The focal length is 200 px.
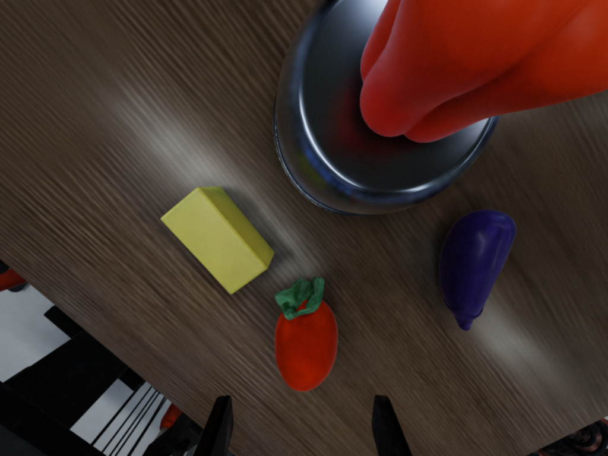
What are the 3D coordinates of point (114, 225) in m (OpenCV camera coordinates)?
(-0.135, -0.002, 0.141)

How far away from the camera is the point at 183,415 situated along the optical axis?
9.28 inches

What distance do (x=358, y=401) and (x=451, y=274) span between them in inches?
5.53

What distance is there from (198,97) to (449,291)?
20.6 cm

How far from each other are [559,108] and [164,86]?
9.76 inches

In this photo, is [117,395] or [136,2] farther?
[117,395]

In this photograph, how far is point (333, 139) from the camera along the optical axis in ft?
0.271

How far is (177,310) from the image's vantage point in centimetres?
15.5

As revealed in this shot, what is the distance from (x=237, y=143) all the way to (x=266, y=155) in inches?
0.79

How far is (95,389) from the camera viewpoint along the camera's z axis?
24.6 cm

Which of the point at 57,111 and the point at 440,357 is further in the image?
the point at 440,357

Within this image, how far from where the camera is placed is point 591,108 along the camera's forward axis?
0.125 meters

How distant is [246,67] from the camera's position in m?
0.120

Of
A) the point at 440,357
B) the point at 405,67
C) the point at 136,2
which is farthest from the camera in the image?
the point at 440,357

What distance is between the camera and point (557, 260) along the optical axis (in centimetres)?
14.7

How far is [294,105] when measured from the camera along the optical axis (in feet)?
0.268

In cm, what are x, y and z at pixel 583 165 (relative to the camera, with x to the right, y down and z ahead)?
(18.7, -4.2, 13.2)
